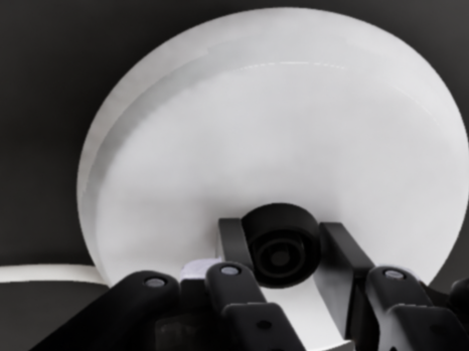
Input: How far ahead along the tool axis is the white power cord at (35,272) from the TCP (inches)?
Output: 1.1 inches.
Input: Estimate the left/right move needed to align the gripper with the white power cord at (35,272). I need it in inches.
Output: 3.6 inches left.
Input: In the gripper's camera frame: up or down to point at the white power cord at (35,272)?
Output: Down.
